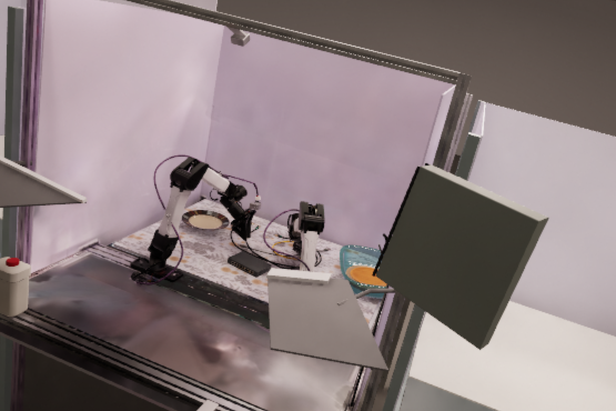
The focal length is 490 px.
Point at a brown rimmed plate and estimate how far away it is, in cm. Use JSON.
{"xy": [204, 219], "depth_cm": 241.0}
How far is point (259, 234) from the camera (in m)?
2.400
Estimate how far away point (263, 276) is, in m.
2.043
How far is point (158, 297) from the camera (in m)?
1.747
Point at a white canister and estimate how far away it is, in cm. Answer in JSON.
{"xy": [16, 279], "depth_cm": 144.4}
